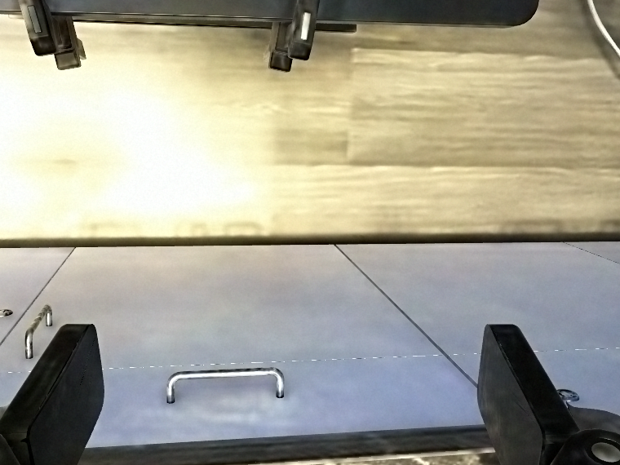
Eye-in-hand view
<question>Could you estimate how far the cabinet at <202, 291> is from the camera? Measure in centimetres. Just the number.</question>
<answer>93.5</answer>
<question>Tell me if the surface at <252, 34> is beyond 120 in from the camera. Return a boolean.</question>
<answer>False</answer>
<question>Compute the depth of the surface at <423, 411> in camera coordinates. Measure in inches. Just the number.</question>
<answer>23.3</answer>
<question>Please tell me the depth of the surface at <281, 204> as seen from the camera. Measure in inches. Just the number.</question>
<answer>52.5</answer>
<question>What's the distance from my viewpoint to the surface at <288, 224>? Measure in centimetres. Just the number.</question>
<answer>134.3</answer>
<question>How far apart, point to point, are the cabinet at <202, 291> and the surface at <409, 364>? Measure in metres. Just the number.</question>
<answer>0.358</answer>
